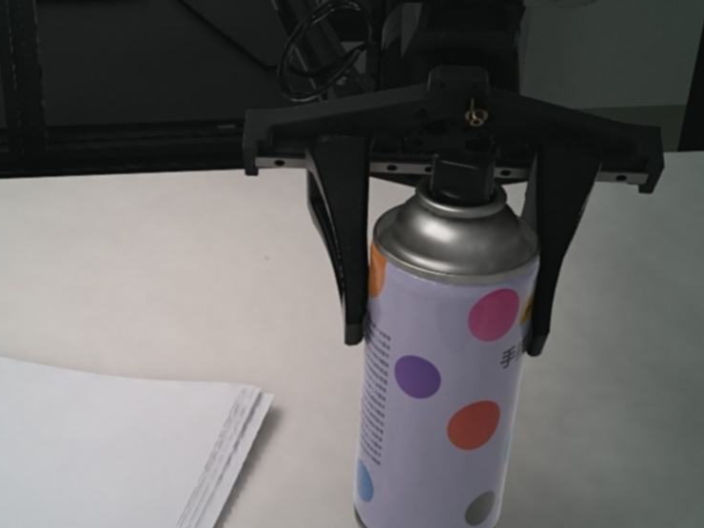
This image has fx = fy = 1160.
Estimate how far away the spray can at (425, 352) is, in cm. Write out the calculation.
Physical span ≈ 5.8 cm
Edge pixels: (364, 344), (522, 367)
Span in the image = √((522 - 364)² + (367 - 344)²) = 160 px
Depth = focal length · physical span / span in the image = 1160 · 5.8 / 160 = 42.0 cm
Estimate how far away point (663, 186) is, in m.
0.86
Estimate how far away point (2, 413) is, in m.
0.60
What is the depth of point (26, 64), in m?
0.91
